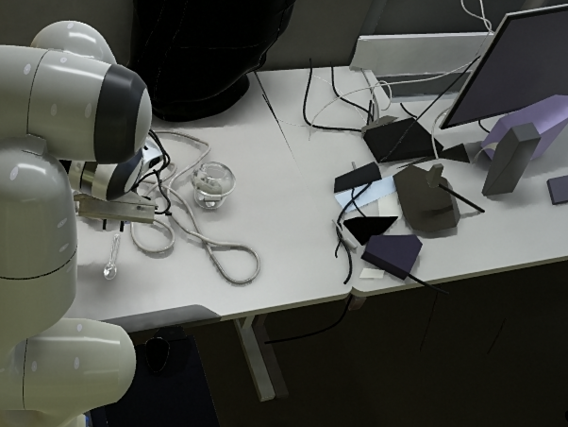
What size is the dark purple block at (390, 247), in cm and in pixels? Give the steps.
Actual size ≈ 11.5 cm
Endpoints: (370, 238), (415, 260)
Apparent size = √((415 - 370)² + (260 - 238)²) = 50 px
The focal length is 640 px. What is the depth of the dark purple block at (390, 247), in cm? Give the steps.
Distance = focal length × actual size / apparent size = 640 × 11.5 / 50 = 147.2 cm
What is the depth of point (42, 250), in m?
0.621
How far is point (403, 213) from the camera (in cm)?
161.1
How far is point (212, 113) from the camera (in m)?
1.703
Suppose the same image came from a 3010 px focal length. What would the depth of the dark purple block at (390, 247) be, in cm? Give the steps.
Distance = focal length × actual size / apparent size = 3010 × 11.5 / 50 = 692.3 cm
